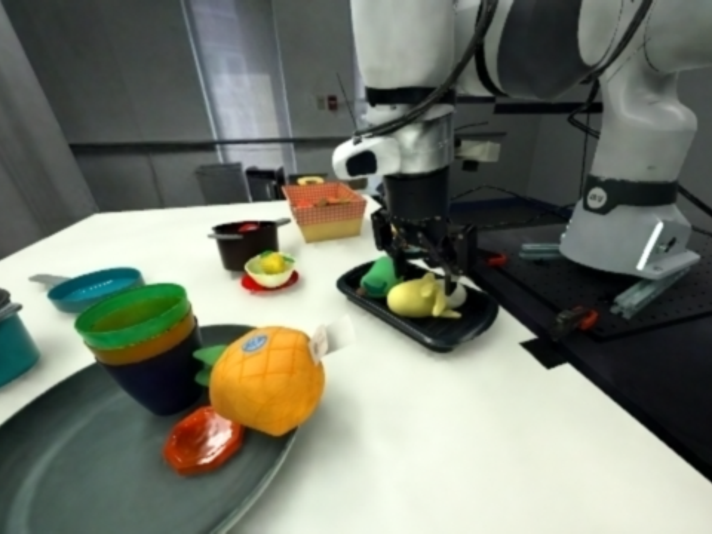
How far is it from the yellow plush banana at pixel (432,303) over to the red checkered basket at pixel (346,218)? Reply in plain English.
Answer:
Roughly 15.2 inches.
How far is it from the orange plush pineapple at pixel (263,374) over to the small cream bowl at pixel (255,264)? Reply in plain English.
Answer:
Roughly 14.2 inches.
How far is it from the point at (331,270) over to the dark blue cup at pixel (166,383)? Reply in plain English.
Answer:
Roughly 13.7 inches.
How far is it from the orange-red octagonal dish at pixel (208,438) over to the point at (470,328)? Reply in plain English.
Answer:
Roughly 11.7 inches.
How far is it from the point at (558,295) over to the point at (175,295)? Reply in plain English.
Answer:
Roughly 20.9 inches.
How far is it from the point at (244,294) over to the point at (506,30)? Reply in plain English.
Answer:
Roughly 19.7 inches.
